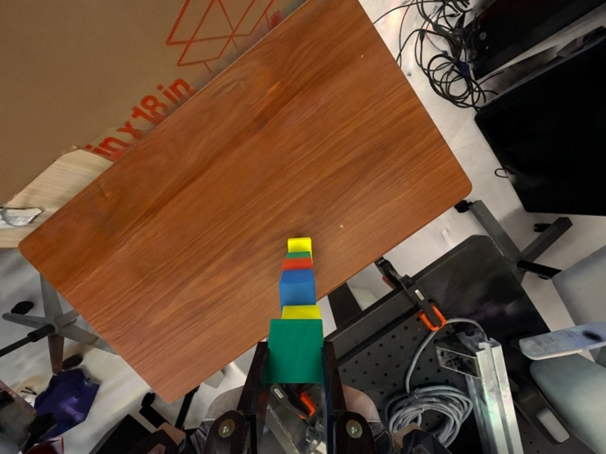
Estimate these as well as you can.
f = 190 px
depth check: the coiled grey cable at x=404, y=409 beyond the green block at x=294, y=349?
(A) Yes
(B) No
A
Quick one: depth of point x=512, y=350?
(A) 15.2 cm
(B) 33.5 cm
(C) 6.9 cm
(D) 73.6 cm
B
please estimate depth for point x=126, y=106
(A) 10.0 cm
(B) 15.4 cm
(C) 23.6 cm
C
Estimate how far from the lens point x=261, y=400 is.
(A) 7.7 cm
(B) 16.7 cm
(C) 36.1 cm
A
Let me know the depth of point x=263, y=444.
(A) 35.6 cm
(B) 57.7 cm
A
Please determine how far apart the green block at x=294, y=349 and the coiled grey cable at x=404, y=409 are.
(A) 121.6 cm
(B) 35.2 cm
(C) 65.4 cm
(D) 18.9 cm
B
